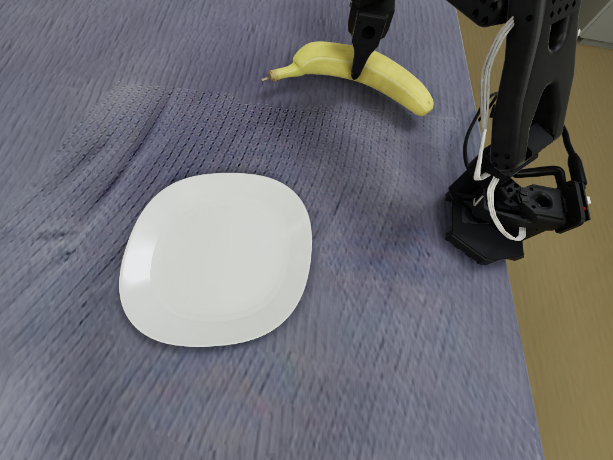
depth from camera for the yellow banana near (x=338, y=62)
Measure in inches. Round it. Answer: 16 inches.
What's the camera's distance to the white plate near (x=236, y=233)? Measure in inches. Round it. Answer: 13 inches.
Does the camera see the surface at (x=276, y=61) from a shorter distance than the surface at (x=612, y=381)? Answer: Yep.
The surface at (x=70, y=344) and the white plate near (x=236, y=233): distance? Measure in inches. Round it. Answer: 8 inches.
i need the depth for the surface at (x=160, y=147)
Measure in inches. Round it. Answer: 15 inches.
what depth is the surface at (x=375, y=85) at
Measure in inches. Round it. Answer: 16 inches.
